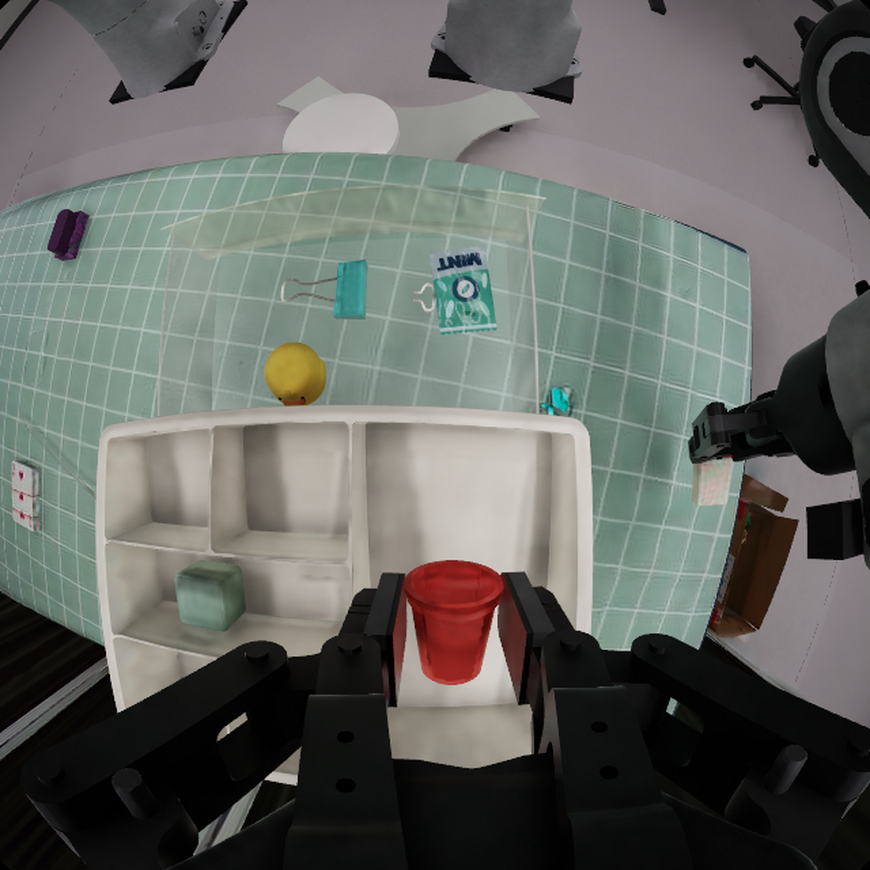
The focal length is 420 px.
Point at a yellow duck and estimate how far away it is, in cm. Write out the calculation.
Pixel: (291, 374)
Edges: (274, 395), (316, 353)
Span in the image = sqrt((316 - 274)^2 + (395 - 353)^2) = 59 px
Real span ≈ 3.2 cm
Depth = focal length * real span / span in the image = 420 * 3.2 / 59 = 22.8 cm
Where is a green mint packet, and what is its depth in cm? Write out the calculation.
Pixel: (453, 280)
Edges: (435, 294), (490, 286)
Span in the image = sqrt((490 - 435)^2 + (294 - 286)^2) = 56 px
Real span ≈ 3.3 cm
Depth = focal length * real span / span in the image = 420 * 3.3 / 56 = 24.8 cm
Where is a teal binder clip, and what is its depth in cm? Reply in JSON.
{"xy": [347, 284], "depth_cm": 23.1}
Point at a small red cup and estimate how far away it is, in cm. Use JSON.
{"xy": [458, 605], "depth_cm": 10.4}
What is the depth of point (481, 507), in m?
0.181
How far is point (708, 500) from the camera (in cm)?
29.5
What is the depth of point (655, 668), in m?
0.064
